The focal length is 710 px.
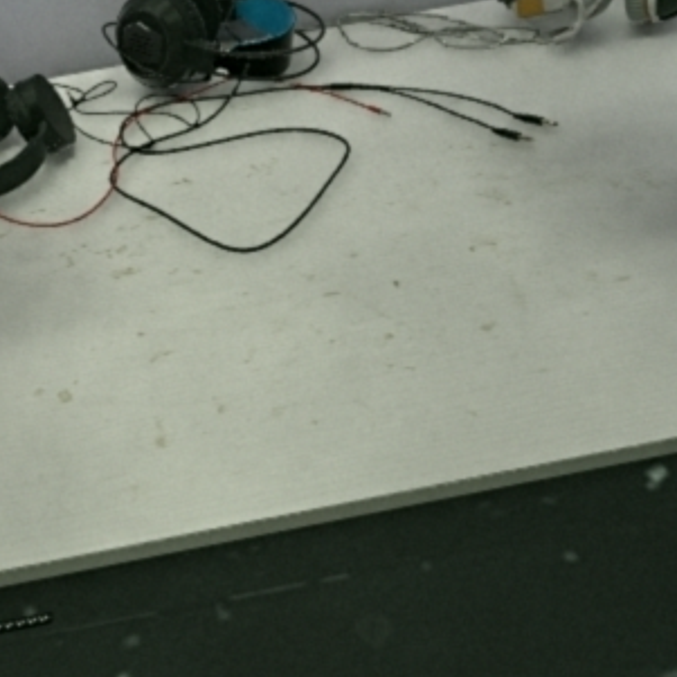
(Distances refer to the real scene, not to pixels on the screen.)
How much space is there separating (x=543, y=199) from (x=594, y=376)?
18.5 centimetres

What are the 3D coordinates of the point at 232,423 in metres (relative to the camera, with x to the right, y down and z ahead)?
(-0.057, 0.044, 0.370)

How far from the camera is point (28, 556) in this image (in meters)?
0.309

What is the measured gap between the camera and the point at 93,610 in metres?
0.303

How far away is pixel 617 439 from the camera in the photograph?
0.360 meters

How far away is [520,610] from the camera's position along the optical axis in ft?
0.972

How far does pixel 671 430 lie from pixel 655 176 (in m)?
0.255

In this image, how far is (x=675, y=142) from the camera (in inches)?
23.13

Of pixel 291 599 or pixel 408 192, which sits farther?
pixel 408 192

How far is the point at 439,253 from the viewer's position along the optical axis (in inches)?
19.09

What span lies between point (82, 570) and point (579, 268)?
1.106ft

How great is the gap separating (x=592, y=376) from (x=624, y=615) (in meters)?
0.130

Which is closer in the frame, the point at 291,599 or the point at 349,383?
the point at 291,599

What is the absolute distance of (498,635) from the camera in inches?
11.36

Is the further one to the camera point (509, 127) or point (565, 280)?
point (509, 127)

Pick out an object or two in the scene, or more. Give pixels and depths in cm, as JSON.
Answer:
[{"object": "black headphones", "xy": [41, 120], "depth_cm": 59.3}]

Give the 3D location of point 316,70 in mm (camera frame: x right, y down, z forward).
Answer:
(-28, -295, 769)

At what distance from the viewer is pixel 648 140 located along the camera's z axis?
593mm
